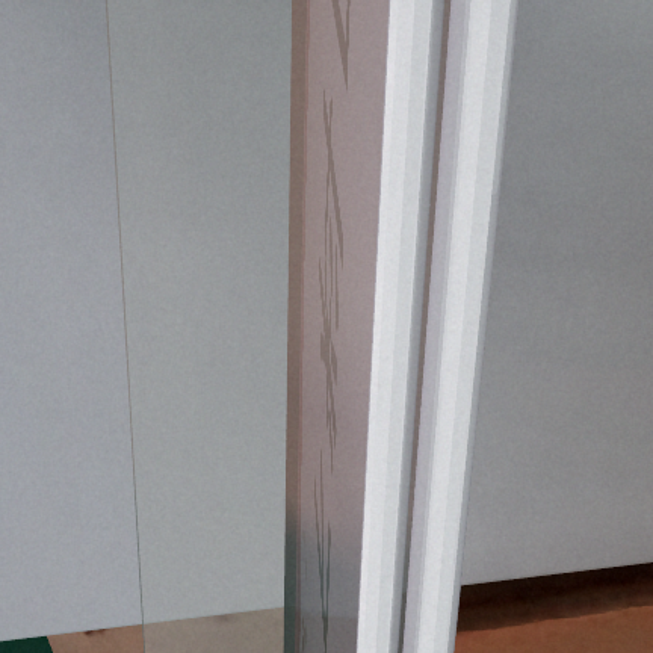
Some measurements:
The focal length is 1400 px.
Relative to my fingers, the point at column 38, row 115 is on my left.
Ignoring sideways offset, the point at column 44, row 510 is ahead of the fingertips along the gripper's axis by 8.9 inches.
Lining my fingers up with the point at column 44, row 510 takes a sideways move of 2.5 inches left.
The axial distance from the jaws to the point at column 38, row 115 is 9.8 inches.
